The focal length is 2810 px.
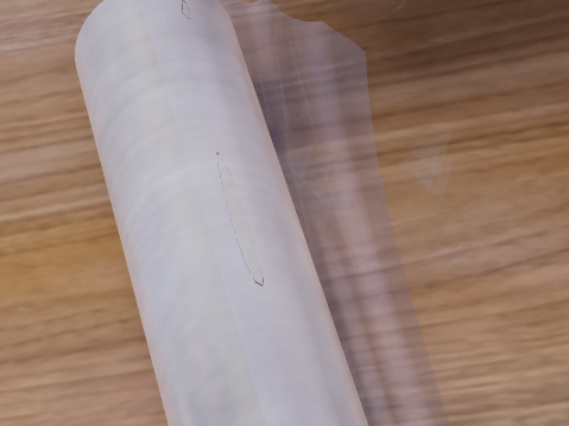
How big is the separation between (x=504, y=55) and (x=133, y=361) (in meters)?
0.15

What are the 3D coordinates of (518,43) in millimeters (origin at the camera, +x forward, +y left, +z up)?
(796, -66, 48)

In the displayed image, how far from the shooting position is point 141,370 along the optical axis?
2.306 feet

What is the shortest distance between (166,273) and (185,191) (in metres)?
0.03

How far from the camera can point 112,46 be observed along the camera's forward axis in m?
0.74

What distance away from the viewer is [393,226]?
73.8cm

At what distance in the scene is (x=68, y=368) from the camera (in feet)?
2.32

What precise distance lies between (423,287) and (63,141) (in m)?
0.12

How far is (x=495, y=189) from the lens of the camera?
74.6cm

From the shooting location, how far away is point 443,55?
0.80 m

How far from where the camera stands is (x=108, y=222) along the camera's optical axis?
75.0cm

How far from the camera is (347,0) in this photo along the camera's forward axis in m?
0.82

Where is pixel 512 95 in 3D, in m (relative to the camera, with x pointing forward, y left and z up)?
(0.778, -0.063, 0.032)

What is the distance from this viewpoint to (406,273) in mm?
723

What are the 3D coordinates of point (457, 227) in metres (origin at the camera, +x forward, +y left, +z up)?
(0.735, -0.045, -0.004)
